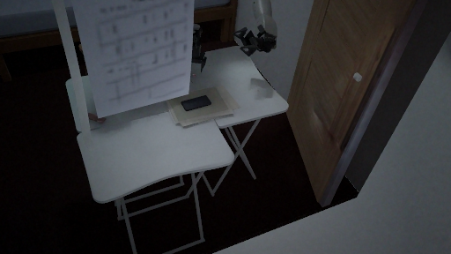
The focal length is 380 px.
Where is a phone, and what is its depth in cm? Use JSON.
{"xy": [195, 101], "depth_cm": 181.2}
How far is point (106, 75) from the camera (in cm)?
101.9
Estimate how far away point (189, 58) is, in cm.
110.6
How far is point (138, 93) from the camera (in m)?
1.119
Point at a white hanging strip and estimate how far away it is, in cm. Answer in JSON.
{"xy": [56, 3], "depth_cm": 83.5}
